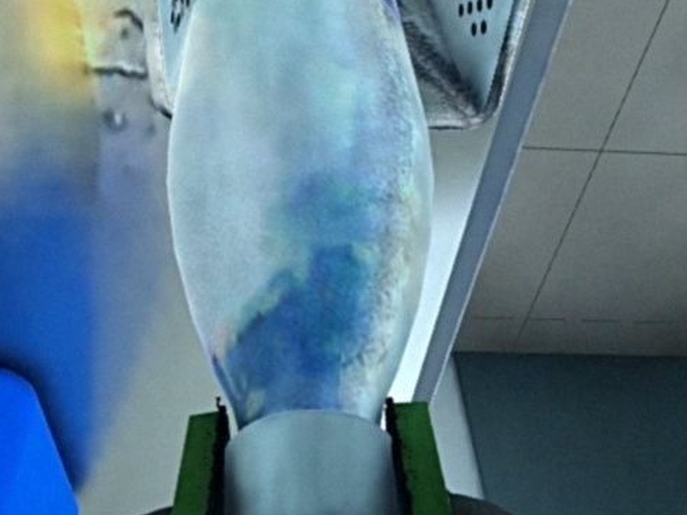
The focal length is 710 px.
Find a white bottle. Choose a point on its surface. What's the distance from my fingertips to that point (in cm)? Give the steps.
Where the fingertips would meet: pixel (310, 443), depth ~ 15.3 cm
White bottle: pixel (269, 96), depth ~ 17.2 cm
Forward = object depth - fingertip depth = 17.2 - 15.3 = 1.9 cm
Right of the fingertips ~ -1.0 cm
Down from the fingertips ~ -7.8 cm
Distance = sqrt(forward**2 + right**2 + down**2) = sqrt(1.9**2 + (-1.0)**2 + (-7.8)**2) = 8.1 cm
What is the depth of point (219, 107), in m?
0.18
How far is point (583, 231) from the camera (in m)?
1.83
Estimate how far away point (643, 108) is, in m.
1.58
